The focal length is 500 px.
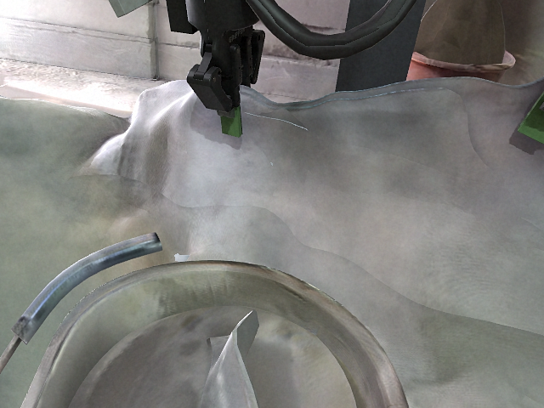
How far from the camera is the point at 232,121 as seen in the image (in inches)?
21.93

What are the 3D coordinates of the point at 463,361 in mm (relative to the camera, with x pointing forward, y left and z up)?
(511, -195, -160)

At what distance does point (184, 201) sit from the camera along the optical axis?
0.619 metres

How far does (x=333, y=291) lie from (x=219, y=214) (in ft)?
0.555

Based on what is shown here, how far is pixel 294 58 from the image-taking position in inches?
51.87

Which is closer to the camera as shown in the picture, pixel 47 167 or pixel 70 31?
pixel 47 167

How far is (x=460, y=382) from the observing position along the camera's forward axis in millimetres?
526

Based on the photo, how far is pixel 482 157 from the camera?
1.465 feet

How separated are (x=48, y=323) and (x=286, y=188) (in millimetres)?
326

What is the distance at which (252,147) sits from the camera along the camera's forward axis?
1.948 feet

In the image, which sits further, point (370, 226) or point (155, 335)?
point (370, 226)

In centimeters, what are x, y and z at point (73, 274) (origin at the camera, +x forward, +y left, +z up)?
(42.6, 16.8, -5.9)

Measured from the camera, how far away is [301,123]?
0.534 m

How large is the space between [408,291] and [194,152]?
289 mm

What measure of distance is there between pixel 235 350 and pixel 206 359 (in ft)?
0.231

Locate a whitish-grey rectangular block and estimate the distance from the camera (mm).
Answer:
(116, 60), 1366 mm

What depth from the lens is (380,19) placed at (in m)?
0.413

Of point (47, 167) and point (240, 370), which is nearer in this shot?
point (240, 370)
